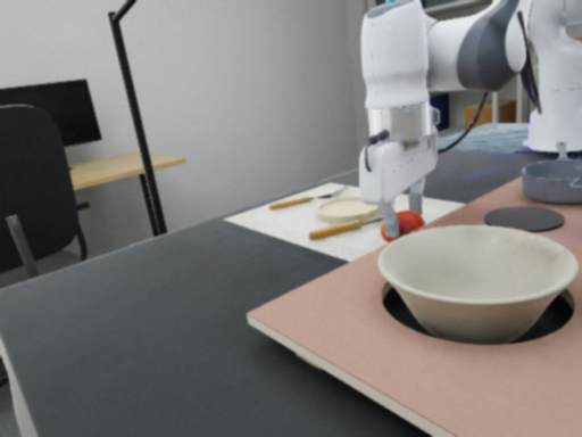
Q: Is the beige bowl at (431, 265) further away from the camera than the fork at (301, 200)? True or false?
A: False.
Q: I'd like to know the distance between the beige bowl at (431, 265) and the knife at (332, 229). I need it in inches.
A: About 10.9 inches.
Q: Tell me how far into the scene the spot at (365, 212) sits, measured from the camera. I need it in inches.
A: About 32.6 inches.
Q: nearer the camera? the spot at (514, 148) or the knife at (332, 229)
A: The knife at (332, 229).
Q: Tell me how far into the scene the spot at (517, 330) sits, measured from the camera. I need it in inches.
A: About 15.9 inches.
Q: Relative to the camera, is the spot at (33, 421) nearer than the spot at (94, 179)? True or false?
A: True.
